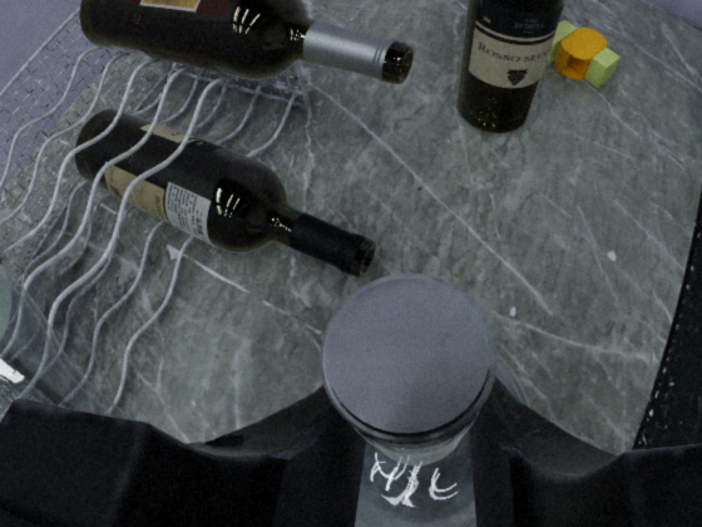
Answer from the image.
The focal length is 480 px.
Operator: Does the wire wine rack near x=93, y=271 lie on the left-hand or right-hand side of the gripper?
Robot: left
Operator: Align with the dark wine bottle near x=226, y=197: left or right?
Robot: left
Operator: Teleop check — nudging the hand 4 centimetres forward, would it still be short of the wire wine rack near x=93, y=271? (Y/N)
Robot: Y
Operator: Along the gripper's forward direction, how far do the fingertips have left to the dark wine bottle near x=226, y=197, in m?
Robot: around 0.173 metres
